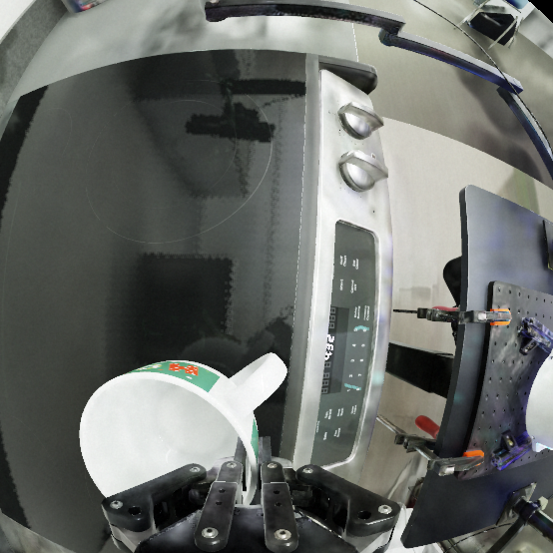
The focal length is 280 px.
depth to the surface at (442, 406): 118.0cm.
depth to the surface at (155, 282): 27.4cm.
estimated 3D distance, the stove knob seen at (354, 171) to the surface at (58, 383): 42.7cm.
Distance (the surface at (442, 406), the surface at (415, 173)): 121.1cm.
